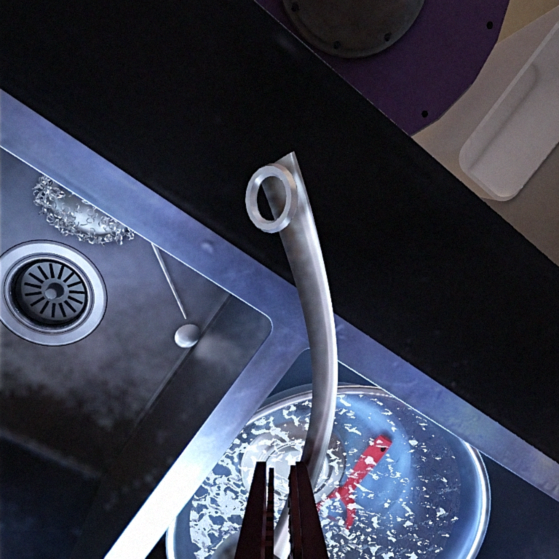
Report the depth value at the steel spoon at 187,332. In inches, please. 16.7 in
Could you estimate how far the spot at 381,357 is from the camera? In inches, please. 9.9 in
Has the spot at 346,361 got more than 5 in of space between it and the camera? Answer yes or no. Yes
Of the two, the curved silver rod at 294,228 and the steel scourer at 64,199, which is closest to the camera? The curved silver rod
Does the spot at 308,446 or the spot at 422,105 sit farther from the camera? The spot at 422,105
